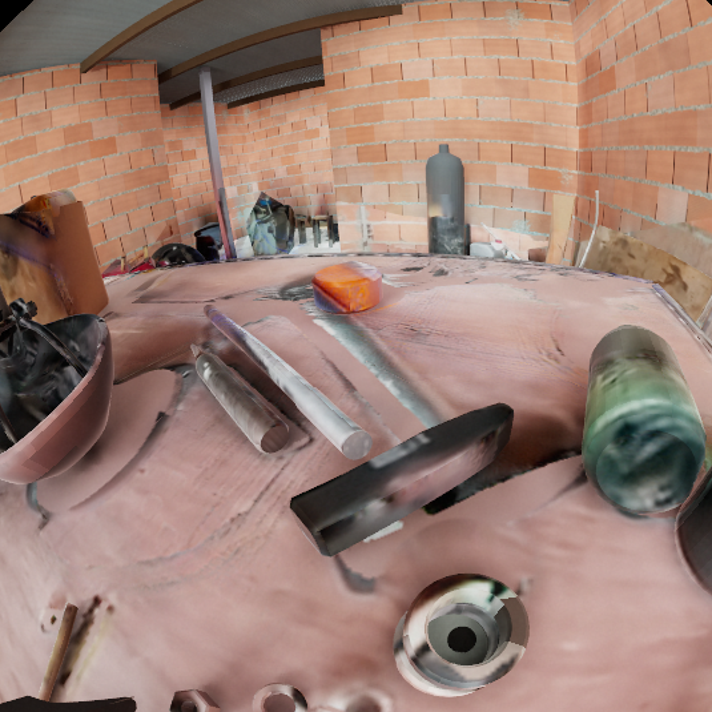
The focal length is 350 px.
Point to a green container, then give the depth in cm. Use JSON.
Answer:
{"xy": [639, 370], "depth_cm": 11.9}

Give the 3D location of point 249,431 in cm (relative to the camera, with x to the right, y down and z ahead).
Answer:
(-5.5, 3.8, 17.2)

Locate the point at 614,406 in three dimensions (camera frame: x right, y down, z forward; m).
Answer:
(0.102, 0.018, 0.112)

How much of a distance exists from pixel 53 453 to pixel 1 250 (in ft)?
1.370

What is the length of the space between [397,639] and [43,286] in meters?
0.547

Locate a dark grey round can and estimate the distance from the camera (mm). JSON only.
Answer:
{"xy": [711, 539], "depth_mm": 70}

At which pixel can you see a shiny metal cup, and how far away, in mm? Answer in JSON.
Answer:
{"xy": [507, 651], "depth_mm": 65}

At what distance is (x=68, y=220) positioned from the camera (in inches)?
14.73

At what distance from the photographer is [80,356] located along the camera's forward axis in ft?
0.675

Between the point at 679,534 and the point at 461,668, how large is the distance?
118 millimetres

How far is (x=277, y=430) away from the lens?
171mm

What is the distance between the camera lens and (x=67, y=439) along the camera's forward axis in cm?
14.6

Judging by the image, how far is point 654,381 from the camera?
0.355 ft

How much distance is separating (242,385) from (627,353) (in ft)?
0.703

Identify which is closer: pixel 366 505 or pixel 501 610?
pixel 501 610

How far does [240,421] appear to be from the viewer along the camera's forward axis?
0.181 metres

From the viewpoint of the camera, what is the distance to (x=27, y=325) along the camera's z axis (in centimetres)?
16.2

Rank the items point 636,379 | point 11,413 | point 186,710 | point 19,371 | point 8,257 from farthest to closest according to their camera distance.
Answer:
point 8,257, point 19,371, point 11,413, point 636,379, point 186,710

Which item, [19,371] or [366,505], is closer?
[366,505]

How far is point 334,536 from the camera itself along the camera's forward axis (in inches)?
4.57
